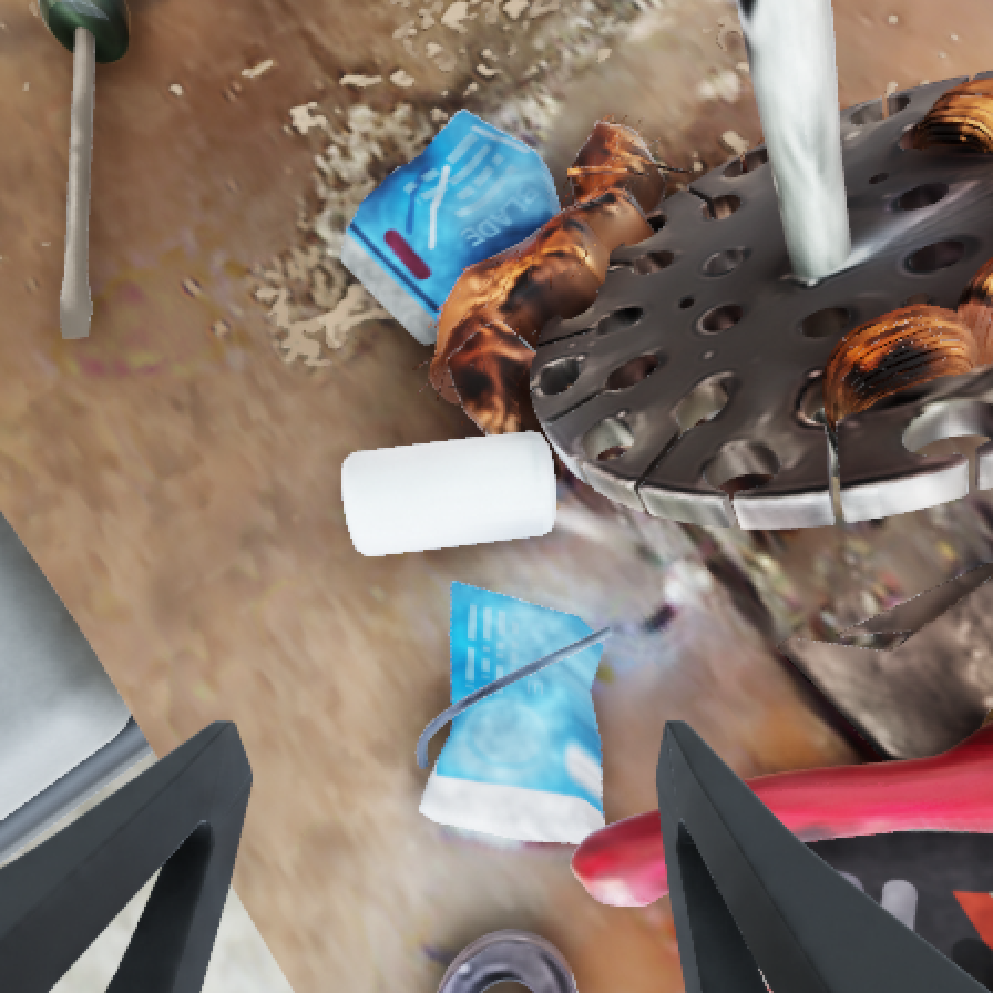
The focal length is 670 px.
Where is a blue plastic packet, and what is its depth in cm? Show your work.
Location: (486, 763)
Edges: (500, 835), (548, 607)
Size in the image = √((548 - 500)² + (835 - 607)²) = 233 px
Actual size ≈ 5.9 cm
Distance = focal length · actual size / size in the image = 670 · 5.9 / 233 = 17.0 cm
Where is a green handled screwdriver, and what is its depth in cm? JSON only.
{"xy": [94, 14], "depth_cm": 19.9}
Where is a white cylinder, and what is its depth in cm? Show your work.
Location: (406, 510)
Edges: (343, 506), (553, 480)
Size in the image = √((553 - 343)² + (506 - 480)²) = 212 px
Actual size ≈ 5.2 cm
Distance = focal length · actual size / size in the image = 670 · 5.2 / 212 = 16.4 cm
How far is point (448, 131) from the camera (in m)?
0.201
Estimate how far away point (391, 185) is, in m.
0.199
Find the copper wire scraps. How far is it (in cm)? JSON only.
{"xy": [519, 298], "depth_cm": 18.0}
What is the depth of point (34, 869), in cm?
6.8
